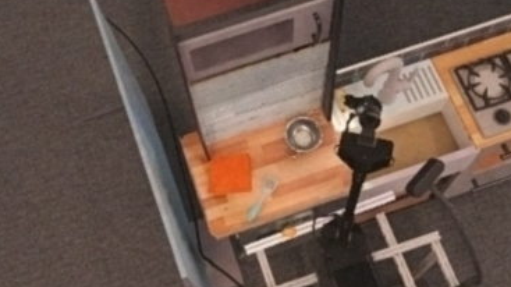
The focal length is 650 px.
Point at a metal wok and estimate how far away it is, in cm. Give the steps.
Position in the image: (300, 134)
Edges: (285, 139), (322, 133)
Size in pixels = √((322 - 285)² + (139 - 133)²) = 37 px
Actual size ≈ 9.6 cm
Distance = focal length × actual size / size in pixels = 650 × 9.6 / 37 = 168.6 cm
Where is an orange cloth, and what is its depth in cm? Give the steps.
Position in the image: (230, 172)
Edges: (210, 175), (250, 172)
Size in pixels = √((250 - 210)² + (175 - 172)²) = 40 px
Actual size ≈ 10.2 cm
Distance = focal length × actual size / size in pixels = 650 × 10.2 / 40 = 165.7 cm
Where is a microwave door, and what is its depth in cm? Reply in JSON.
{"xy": [276, 41], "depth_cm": 135.4}
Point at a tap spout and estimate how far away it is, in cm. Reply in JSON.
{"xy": [391, 82], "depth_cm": 161.1}
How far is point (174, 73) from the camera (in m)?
2.369
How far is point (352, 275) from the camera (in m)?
1.450
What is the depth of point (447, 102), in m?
1.732
